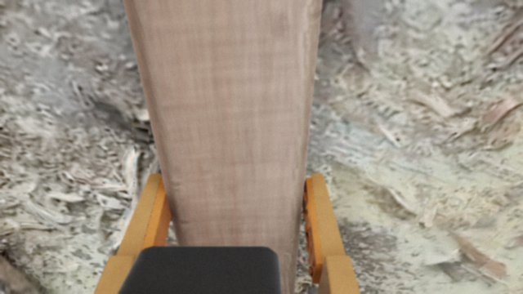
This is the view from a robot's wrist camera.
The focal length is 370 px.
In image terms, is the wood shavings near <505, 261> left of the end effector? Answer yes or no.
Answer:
No.
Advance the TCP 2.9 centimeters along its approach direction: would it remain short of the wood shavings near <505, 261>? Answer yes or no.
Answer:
No.
